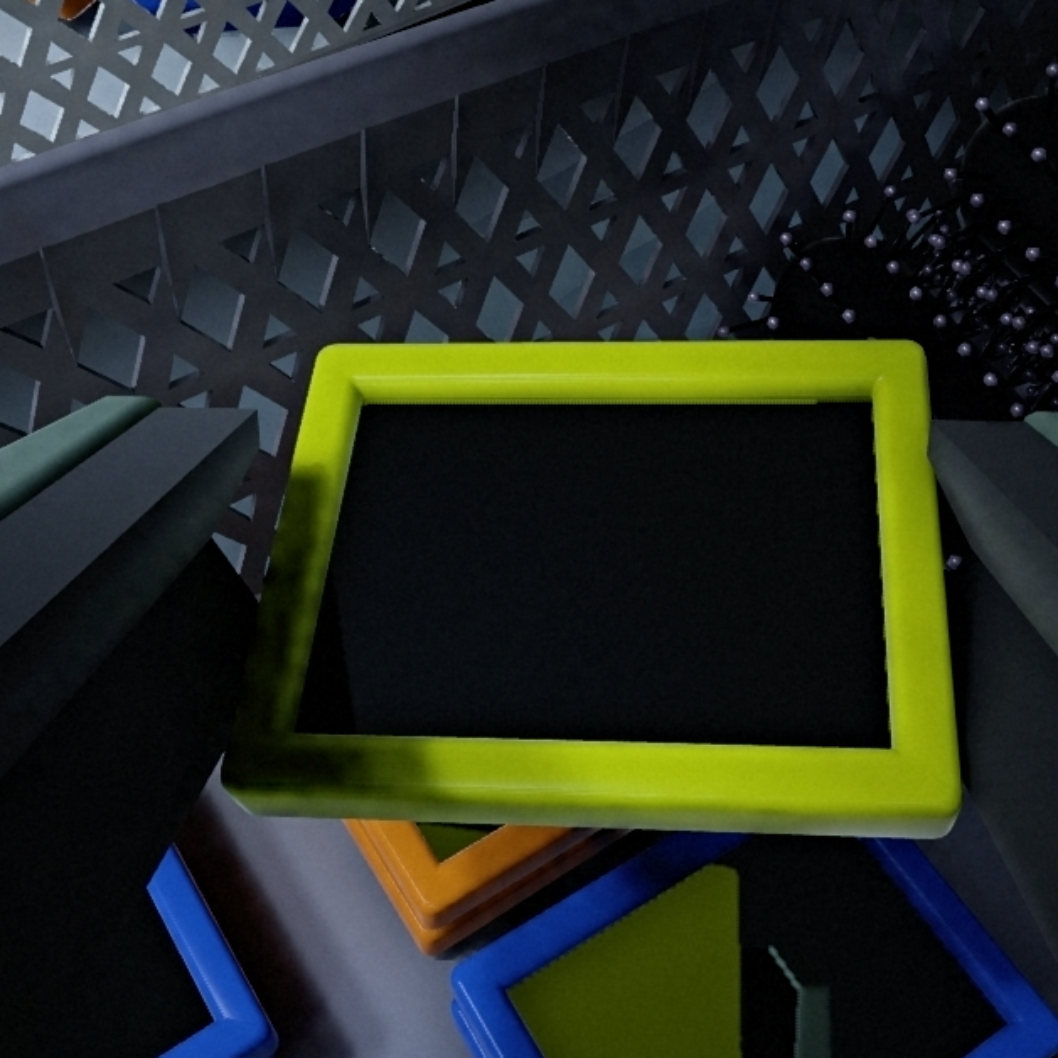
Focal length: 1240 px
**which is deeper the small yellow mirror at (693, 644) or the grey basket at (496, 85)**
the grey basket

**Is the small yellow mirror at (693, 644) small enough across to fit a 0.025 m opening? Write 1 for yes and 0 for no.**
0

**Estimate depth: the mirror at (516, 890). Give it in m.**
0.143 m

